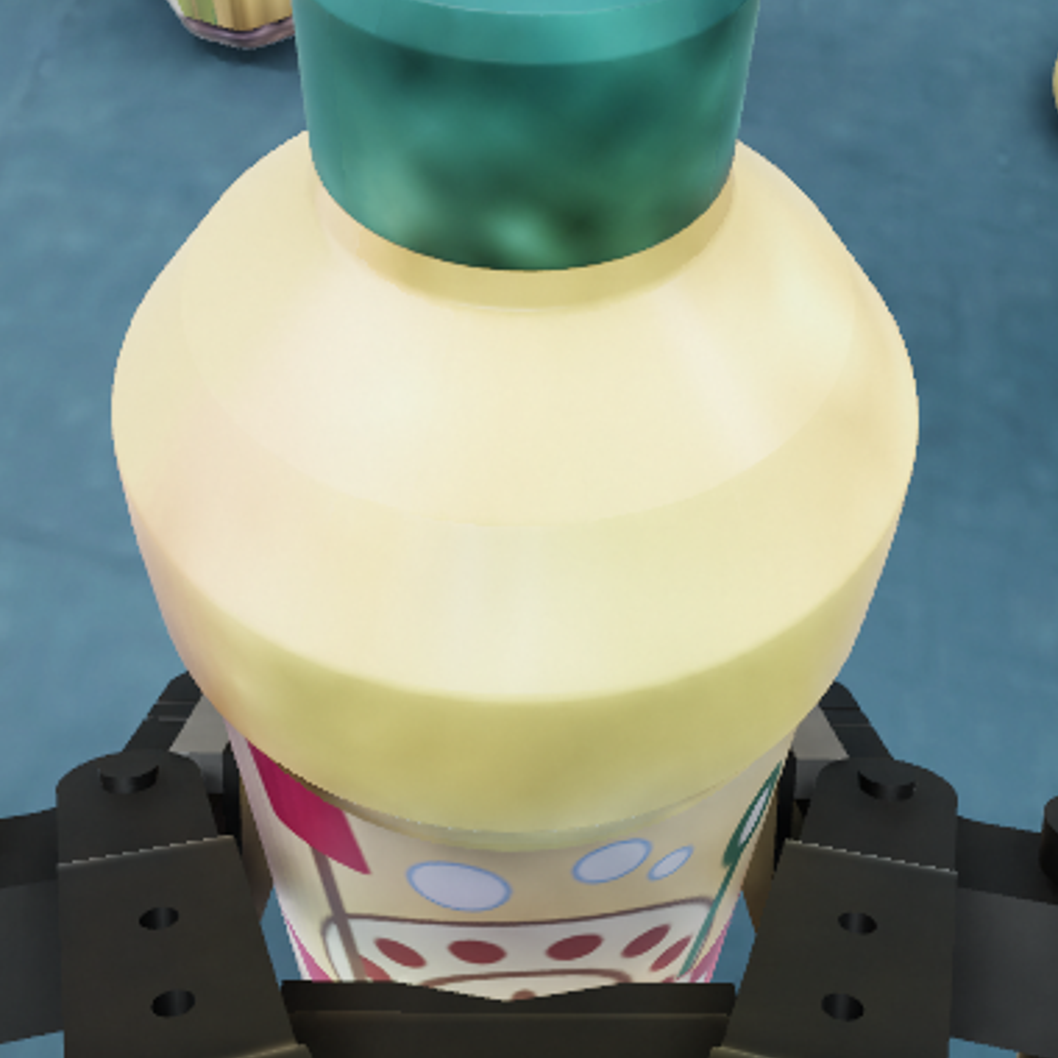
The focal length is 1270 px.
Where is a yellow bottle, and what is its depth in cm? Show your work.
Pixel: (544, 747)
Edge pixels: (142, 558), (879, 577)
Apparent span = √((879 − 142)² + (577 − 558)²) = 737 px
True span ≈ 4.9 cm
Distance = focal length × true span / apparent span = 1270 × 4.9 / 737 = 8.4 cm
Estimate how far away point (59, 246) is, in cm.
31.7
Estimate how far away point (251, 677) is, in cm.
8.4
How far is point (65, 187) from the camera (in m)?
0.324
